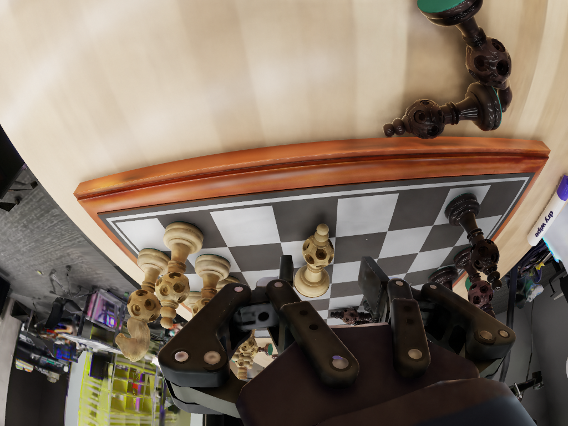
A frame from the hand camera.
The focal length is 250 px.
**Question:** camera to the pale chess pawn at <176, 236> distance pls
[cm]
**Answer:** That's 15.6 centimetres.

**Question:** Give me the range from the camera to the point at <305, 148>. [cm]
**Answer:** I'd say 13.8 centimetres.

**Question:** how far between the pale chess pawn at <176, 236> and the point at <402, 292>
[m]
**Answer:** 0.137 metres

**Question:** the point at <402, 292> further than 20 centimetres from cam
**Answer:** No.

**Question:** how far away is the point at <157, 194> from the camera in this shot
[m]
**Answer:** I'd say 0.144 metres.

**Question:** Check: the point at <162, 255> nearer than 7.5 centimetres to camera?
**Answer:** No.

